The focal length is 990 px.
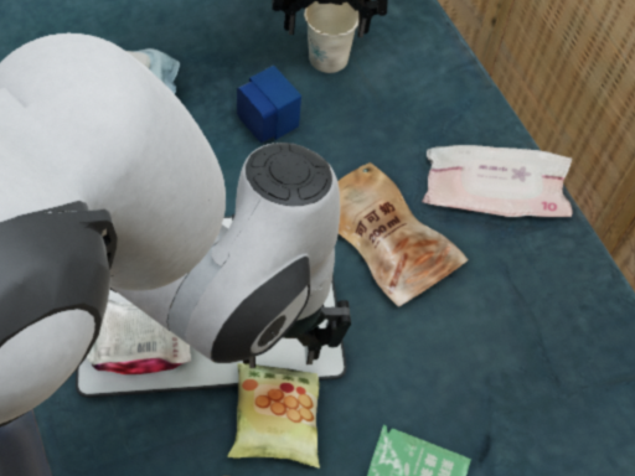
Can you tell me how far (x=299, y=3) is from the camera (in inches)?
49.58

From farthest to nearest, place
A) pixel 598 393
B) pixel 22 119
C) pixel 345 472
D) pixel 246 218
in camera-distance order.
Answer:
pixel 598 393
pixel 345 472
pixel 246 218
pixel 22 119

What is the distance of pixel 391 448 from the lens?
1.076 metres

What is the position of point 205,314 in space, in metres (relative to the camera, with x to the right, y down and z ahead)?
(-0.086, 0.058, 0.752)

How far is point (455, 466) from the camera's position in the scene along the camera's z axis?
1.070 m

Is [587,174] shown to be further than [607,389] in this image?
Yes

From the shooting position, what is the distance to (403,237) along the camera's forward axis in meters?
1.203

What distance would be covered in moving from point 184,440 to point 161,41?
58.7 centimetres

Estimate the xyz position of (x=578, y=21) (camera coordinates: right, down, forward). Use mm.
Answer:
(441, -365, 1701)

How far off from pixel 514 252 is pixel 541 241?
40 millimetres

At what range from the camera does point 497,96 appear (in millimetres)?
1364

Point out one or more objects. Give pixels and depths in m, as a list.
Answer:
- yellow food packet [266,428]: 1.056 m
- blue box [273,114]: 1.249 m
- brown spout pouch [391,223]: 1.217 m

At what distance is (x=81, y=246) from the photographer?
0.402 meters

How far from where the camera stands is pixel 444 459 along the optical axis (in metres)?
1.074

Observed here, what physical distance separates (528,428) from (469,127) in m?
0.425

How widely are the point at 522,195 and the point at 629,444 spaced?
0.332m

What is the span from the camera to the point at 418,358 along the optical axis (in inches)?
44.95

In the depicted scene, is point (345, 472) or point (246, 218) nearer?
point (246, 218)
